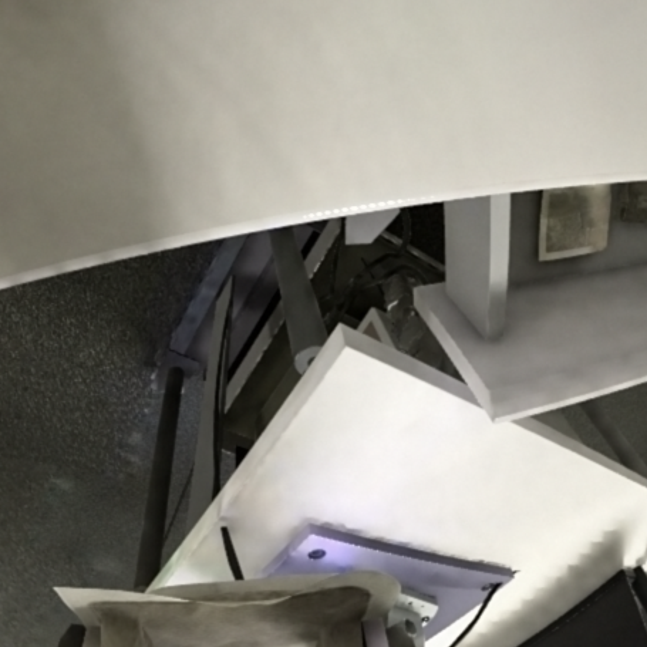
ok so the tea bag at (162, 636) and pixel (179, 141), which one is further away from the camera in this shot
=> Pixel (179, 141).
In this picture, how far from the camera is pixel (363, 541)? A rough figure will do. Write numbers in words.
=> Eighteen inches.
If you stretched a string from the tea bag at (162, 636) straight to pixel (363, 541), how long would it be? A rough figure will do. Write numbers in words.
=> Sixteen inches.
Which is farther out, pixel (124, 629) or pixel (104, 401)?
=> Pixel (104, 401).
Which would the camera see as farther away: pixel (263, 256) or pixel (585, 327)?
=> Pixel (263, 256).
